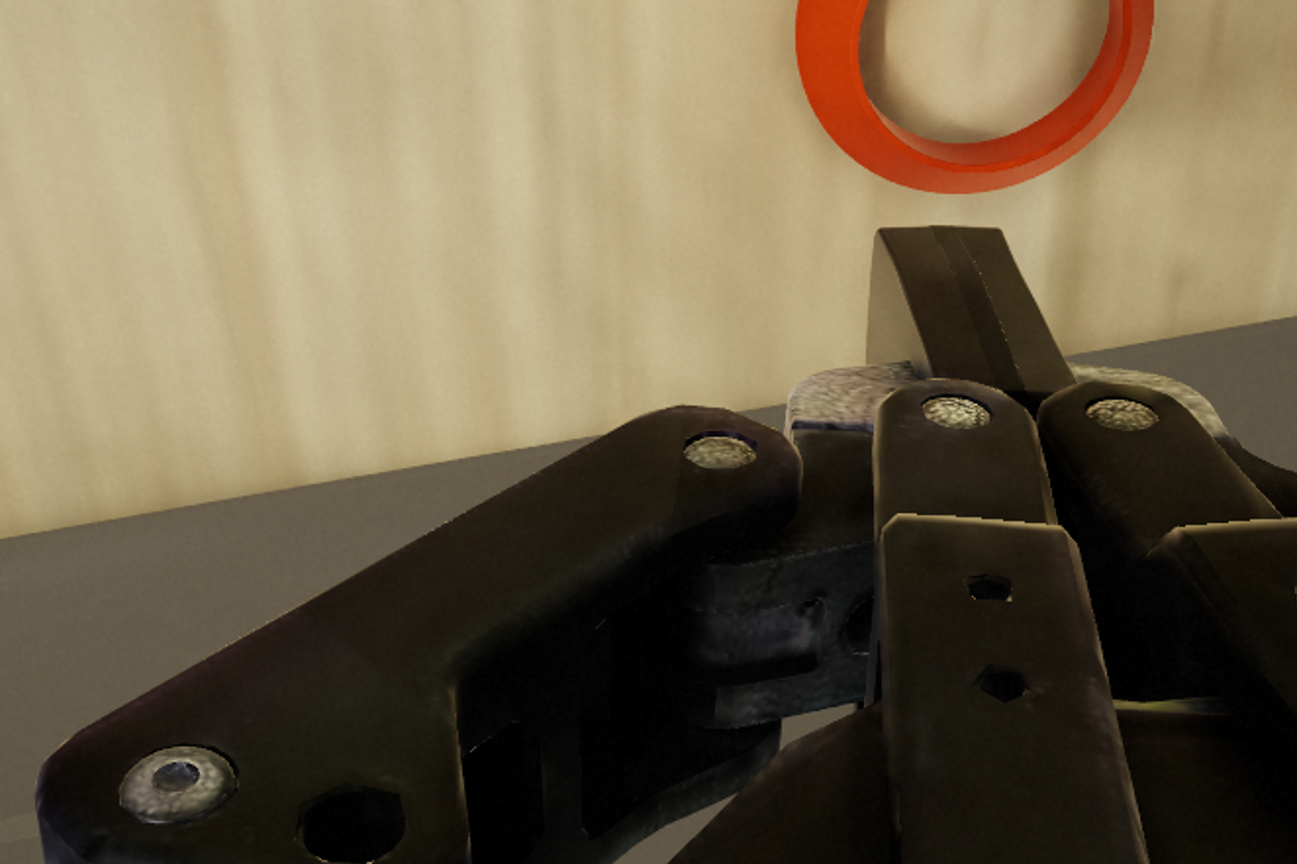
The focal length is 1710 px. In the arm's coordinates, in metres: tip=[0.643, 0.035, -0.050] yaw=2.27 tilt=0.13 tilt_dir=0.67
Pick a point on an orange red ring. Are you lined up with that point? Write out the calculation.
Orange red ring: pixel (978, 165)
Going straight down, the gripper lands at: (874, 124)
Offset right in the image ≈ 0.013 m
Offset up in the image ≈ -0.006 m
Image right, in the arm's axes = (cos(yaw), sin(yaw)) = (cos(2.27), sin(2.27)) = (-0.644, 0.765)
Image up, in the arm's axes = (-sin(yaw), cos(yaw)) = (-0.765, -0.644)
Move = offset right × image right + offset up × image up = 0.013 × (-0.644, 0.765) + (-0.006) × (-0.765, -0.644) = (-0.004, 0.014) m
Goal = tip + move = (0.643, 0.035) + (-0.004, 0.014) = (0.639, 0.049) m
Length of the move = √((-0.004)² + 0.014²) = 0.015 m
Lined up (within 0.02 m)? 0.015 < 0.02, so yes
